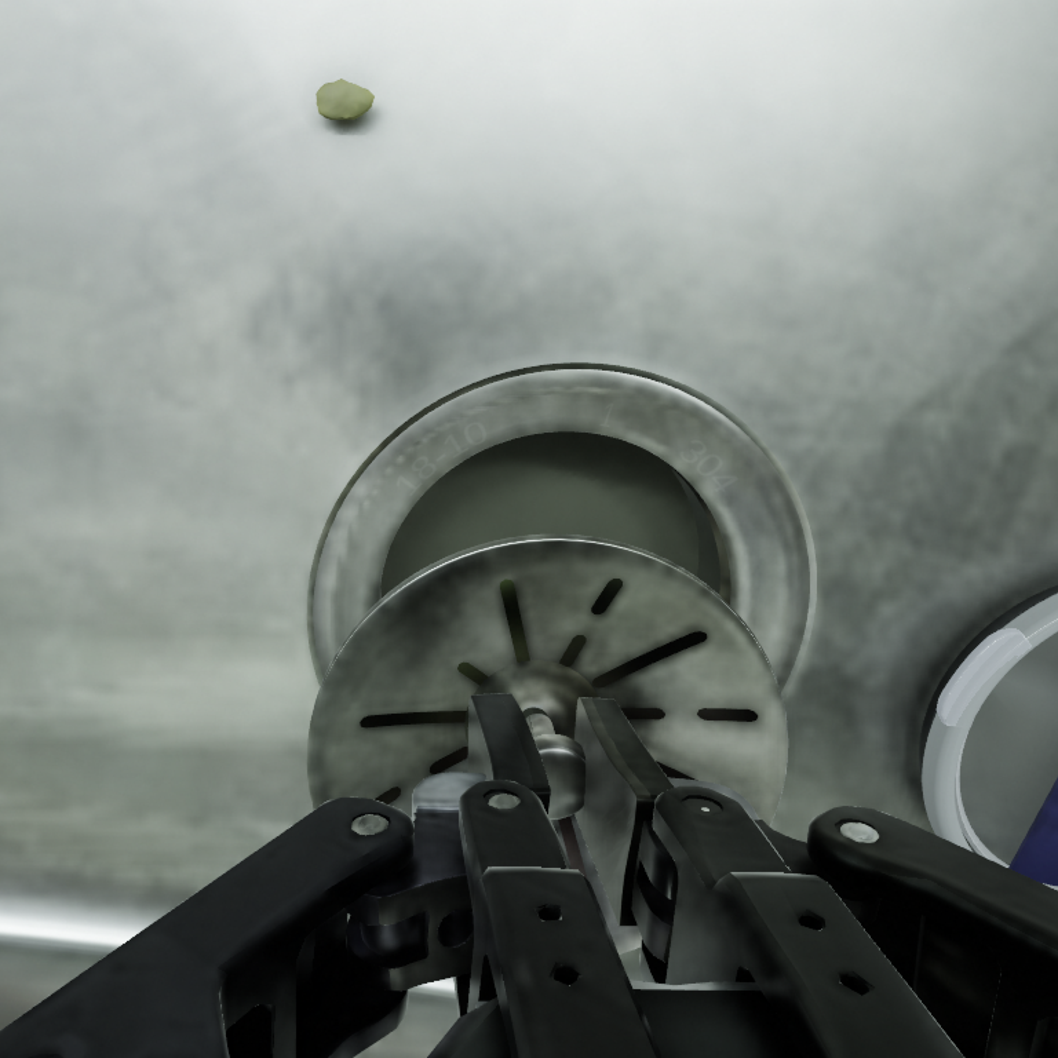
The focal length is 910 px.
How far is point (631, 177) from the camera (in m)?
0.186
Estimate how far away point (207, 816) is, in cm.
23.4
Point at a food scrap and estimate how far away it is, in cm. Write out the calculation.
Position in the image: (346, 106)
Edge pixels: (317, 99), (372, 99)
Size in the image = 372 - 317 = 55 px
Physical size ≈ 1.1 cm
Distance from the camera = focal length × physical size / size in the image = 910 × 1.1 / 55 = 18.2 cm
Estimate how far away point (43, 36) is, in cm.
17.6
